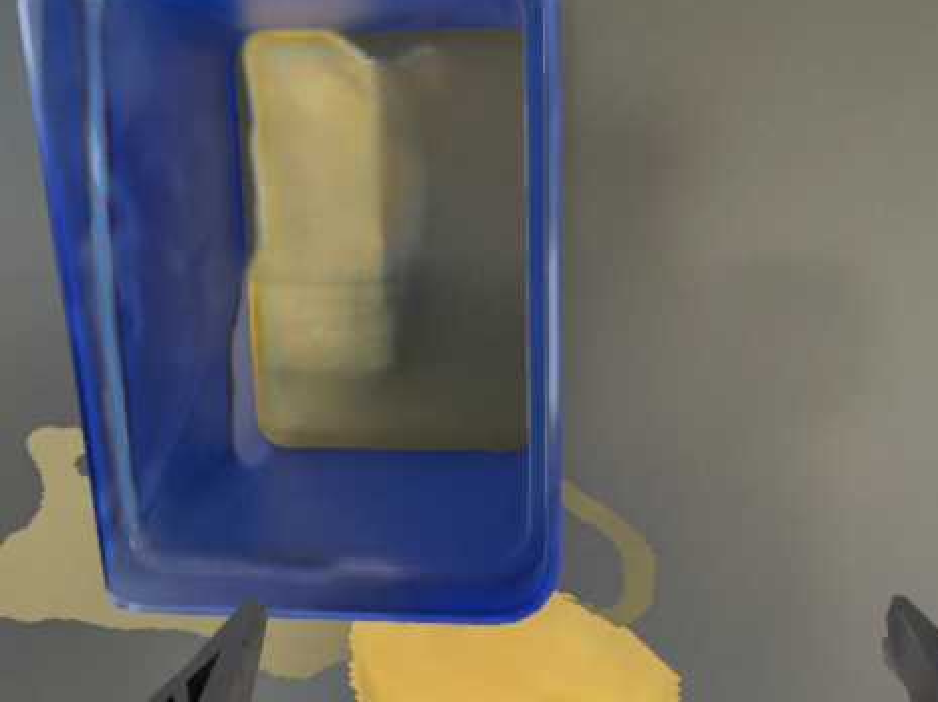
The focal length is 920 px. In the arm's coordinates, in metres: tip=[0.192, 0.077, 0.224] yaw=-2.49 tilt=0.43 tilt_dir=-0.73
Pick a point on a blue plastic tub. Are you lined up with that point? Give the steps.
Blue plastic tub: pixel (118, 113)
Going straight down, the gripper lands at: (587, 354)
Error right in the picture ≈ -0.104 m
Error up in the picture ≈ 0.073 m
Picture right, in the arm's axes = (cos(yaw), sin(yaw)) = (cos(-2.49), sin(-2.49)) = (-0.795, -0.606)
Picture up, in the arm's axes = (-sin(yaw), cos(yaw)) = (0.606, -0.795)
Move = error right × picture right + error up × picture up = -0.104 × (-0.795, -0.606) + 0.073 × (0.606, -0.795) = (0.127, 0.005) m
Goal = tip + move = (0.192, 0.077) + (0.127, 0.005) = (0.319, 0.082) m
Length of the move = √(0.127² + 0.005²) = 0.127 m
Lined up (within 0.02 m)? 0.127 ≥ 0.02, so no
